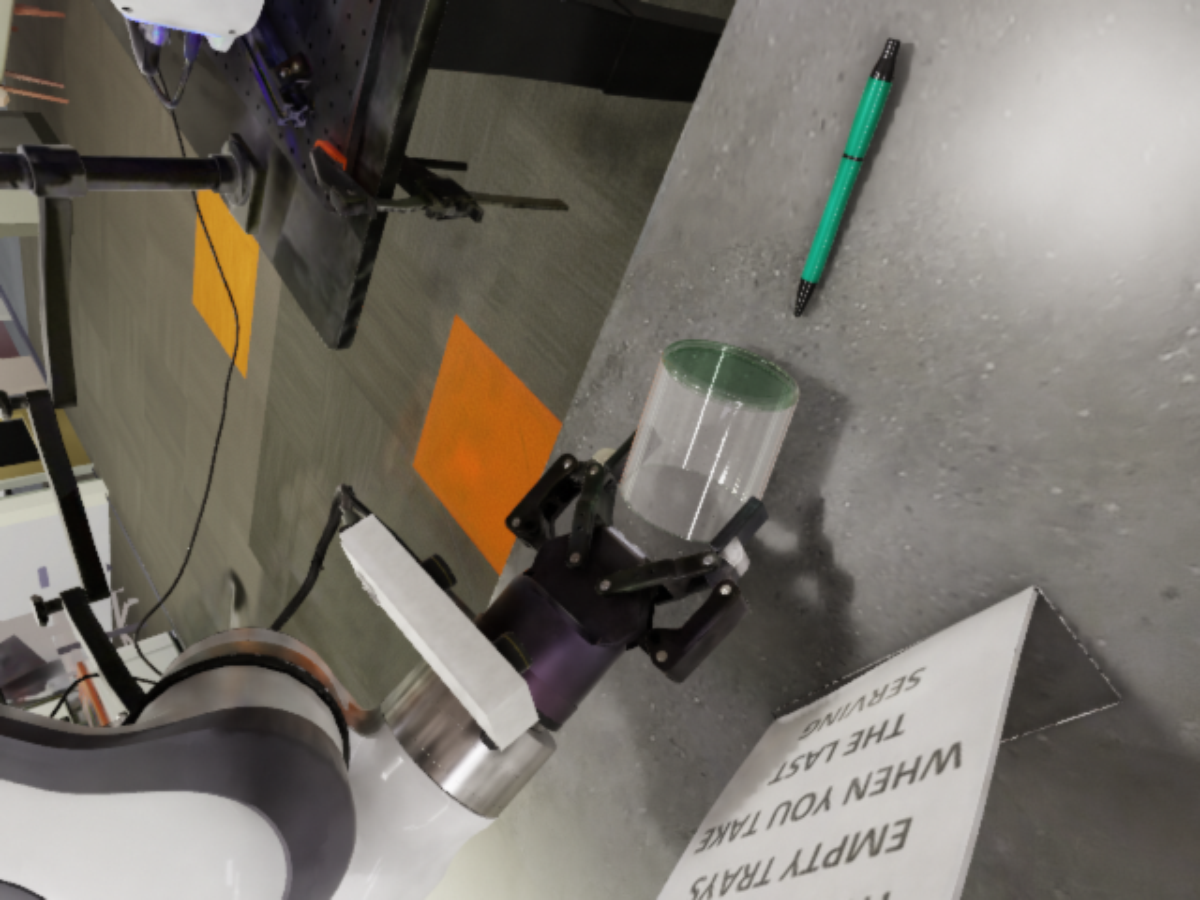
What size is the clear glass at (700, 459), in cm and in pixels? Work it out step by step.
Actual span ≈ 11.4 cm
Edge pixels: (674, 538), (738, 347)
Span in pixels = sqrt((738 - 674)^2 + (538 - 347)^2) = 201 px
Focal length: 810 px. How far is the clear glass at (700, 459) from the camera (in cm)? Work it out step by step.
Depth = focal length * actual span / span in pixels = 810 * 11.4 / 201 = 45.9 cm
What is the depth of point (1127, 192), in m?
0.34
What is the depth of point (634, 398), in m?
0.56
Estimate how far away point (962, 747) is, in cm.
32.5
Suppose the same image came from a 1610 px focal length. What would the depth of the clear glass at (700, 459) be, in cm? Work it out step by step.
Depth = focal length * actual span / span in pixels = 1610 * 11.4 / 201 = 91.3 cm
